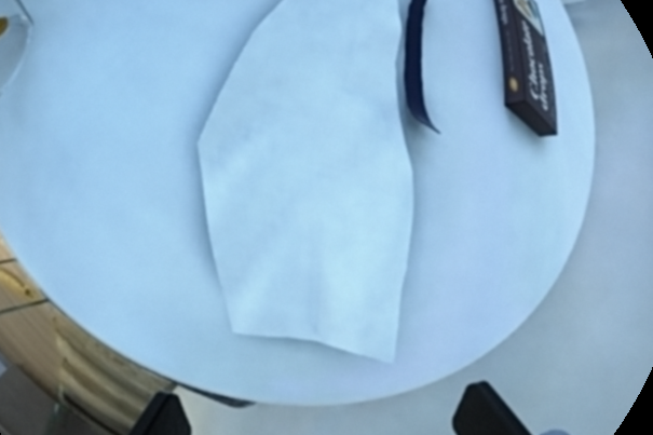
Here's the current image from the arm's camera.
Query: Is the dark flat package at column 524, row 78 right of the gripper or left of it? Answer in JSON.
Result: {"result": "right"}
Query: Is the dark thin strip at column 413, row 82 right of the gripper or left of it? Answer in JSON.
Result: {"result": "right"}
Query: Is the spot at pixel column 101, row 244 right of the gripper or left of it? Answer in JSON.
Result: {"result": "left"}
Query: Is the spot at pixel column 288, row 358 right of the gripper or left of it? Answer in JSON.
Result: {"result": "left"}
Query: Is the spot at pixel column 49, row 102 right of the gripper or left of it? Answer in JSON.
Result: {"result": "left"}
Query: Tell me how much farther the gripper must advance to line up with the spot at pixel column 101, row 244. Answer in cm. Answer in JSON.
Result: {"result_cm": 2}
